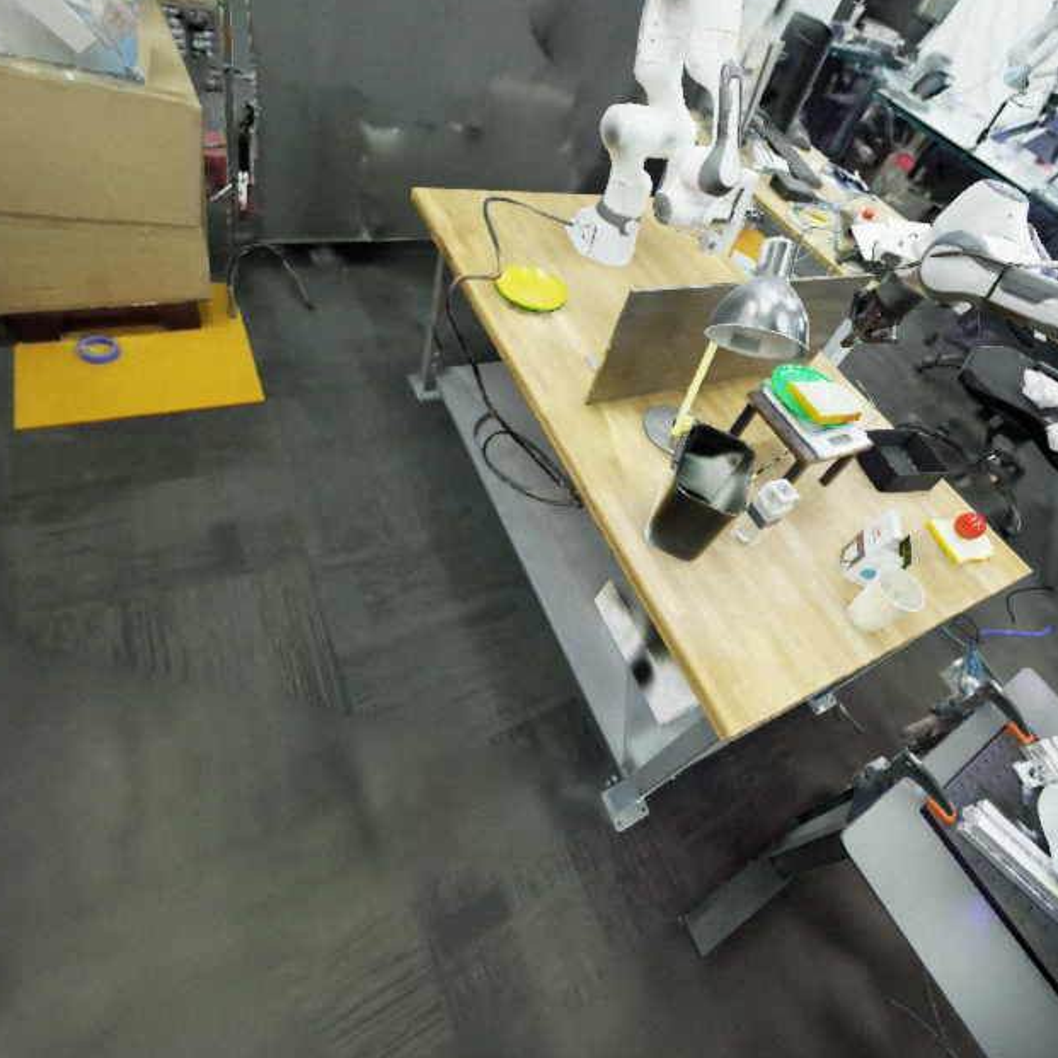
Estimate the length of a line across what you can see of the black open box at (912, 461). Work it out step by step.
Actual size ≈ 20.0 cm
Opposite edges: (856, 461), (943, 461)
Size in pixels = 943 - 856 = 87 px
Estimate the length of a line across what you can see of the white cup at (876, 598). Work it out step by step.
Actual size ≈ 12.7 cm
Opposite edges: (848, 612), (916, 581)
Size in pixels = √((916 - 848)² + (612 - 581)²) = 75 px
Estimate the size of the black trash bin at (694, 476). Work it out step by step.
Actual size ≈ 24.4 cm
Opposite edges: (678, 560), (728, 433)
Size in pixels = √((728 - 678)² + (560 - 433)²) = 136 px
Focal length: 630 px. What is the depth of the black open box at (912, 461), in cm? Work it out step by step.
Depth = focal length × actual size / size in pixels = 630 × 20.0 / 87 = 144.8 cm
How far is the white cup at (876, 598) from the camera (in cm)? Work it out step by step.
Depth = focal length × actual size / size in pixels = 630 × 12.7 / 75 = 106.7 cm
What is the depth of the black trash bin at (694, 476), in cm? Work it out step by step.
Depth = focal length × actual size / size in pixels = 630 × 24.4 / 136 = 113.0 cm
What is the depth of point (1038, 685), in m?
1.160
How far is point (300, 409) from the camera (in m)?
2.005
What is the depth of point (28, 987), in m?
1.045
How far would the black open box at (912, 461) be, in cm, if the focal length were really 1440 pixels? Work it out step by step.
Depth = focal length × actual size / size in pixels = 1440 × 20.0 / 87 = 331.0 cm
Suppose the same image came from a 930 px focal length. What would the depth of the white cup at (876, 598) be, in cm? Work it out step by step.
Depth = focal length × actual size / size in pixels = 930 × 12.7 / 75 = 157.5 cm
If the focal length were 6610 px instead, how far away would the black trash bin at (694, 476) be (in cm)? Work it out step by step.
Depth = focal length × actual size / size in pixels = 6610 × 24.4 / 136 = 1185.9 cm
